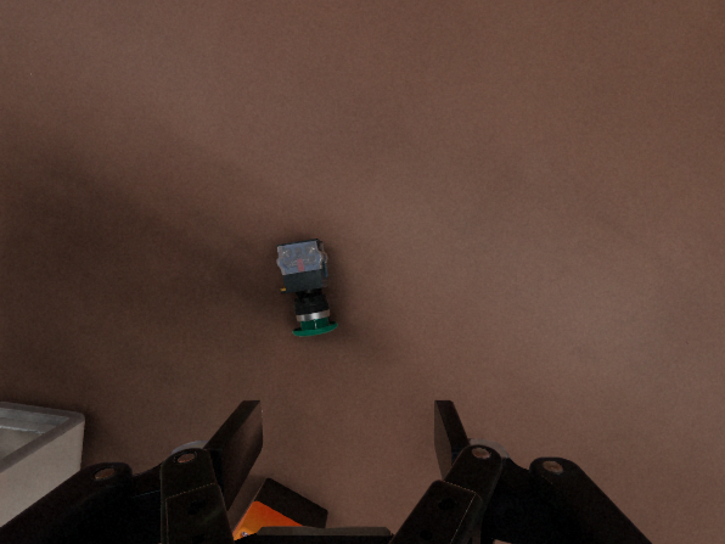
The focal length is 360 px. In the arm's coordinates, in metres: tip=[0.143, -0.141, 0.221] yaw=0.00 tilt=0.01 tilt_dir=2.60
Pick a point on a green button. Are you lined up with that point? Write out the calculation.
Green button: at (292, 262)
Where the gripper would land: (370, 325)
Error right in the image ≈ -0.062 m
Error up in the image ≈ 0.059 m
Image right, in the arm's axes = (cos(yaw), sin(yaw)) = (cos(0.00), sin(0.00)) = (1.000, 0.000)
Image up, in the arm's axes = (-sin(yaw), cos(yaw)) = (0.000, 1.000)
Move = error right × image right + error up × image up = -0.062 × (1.000, 0.000) + 0.059 × (0.000, 1.000) = (-0.062, 0.059) m
Target = tip + move = (0.143, -0.141) + (-0.062, 0.059) = (0.081, -0.082) m
Length of the move = √((-0.062)² + 0.059²) = 0.086 m
Lined up (within 0.02 m)? 0.086 ≥ 0.02, so no
